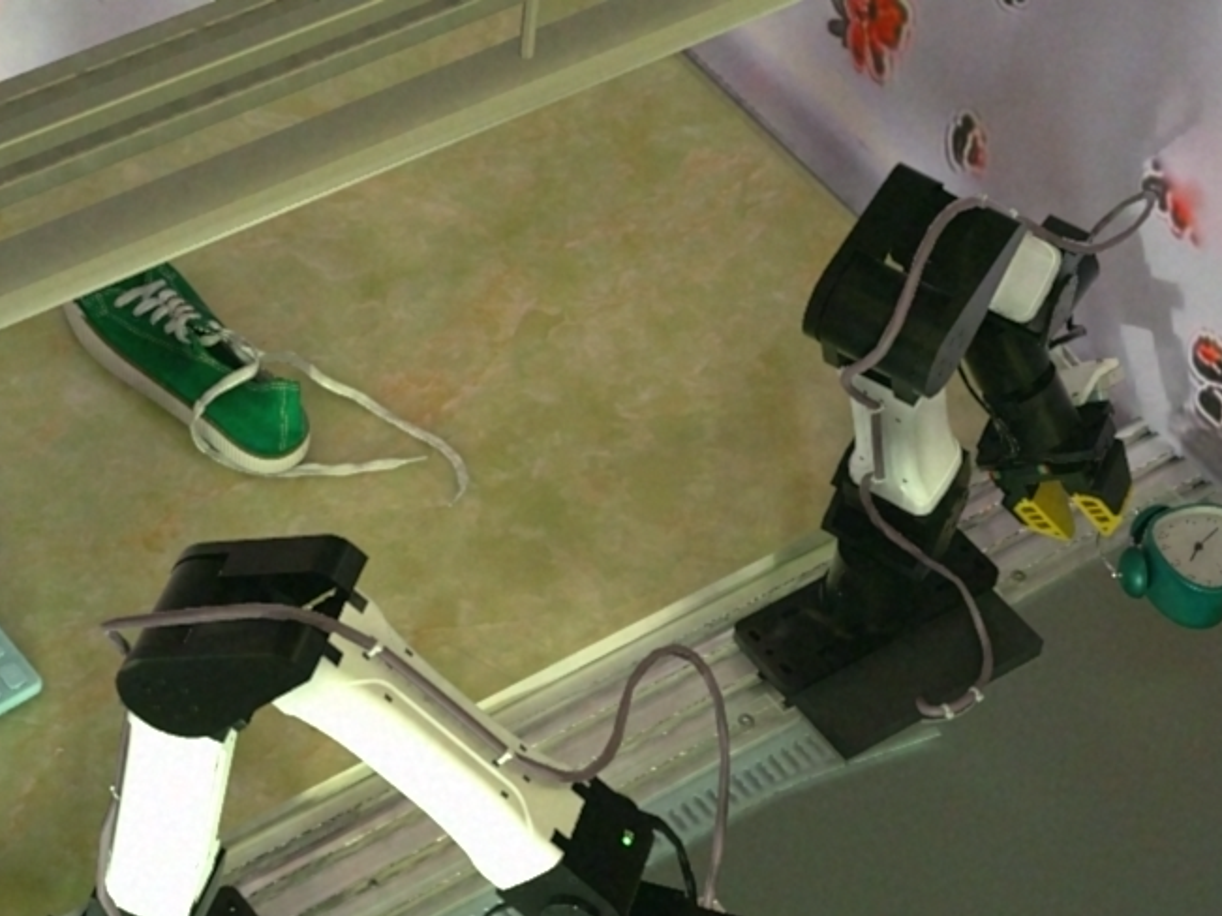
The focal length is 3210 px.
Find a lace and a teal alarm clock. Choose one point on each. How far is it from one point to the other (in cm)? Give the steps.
Lace: pixel (316, 374), depth ~ 239.1 cm
Teal alarm clock: pixel (1181, 545), depth ~ 233.2 cm
Gap across the image ~ 64.5 cm
Depth gap = 239.1 - 233.2 = 5.9 cm
Straight-line distance = sqrt(gap across the image**2 + depth gap**2) = sqrt(64.5**2 + 5.9**2) = 64.8 cm
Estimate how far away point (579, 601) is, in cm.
230.6
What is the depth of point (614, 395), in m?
2.444
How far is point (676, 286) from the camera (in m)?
2.528
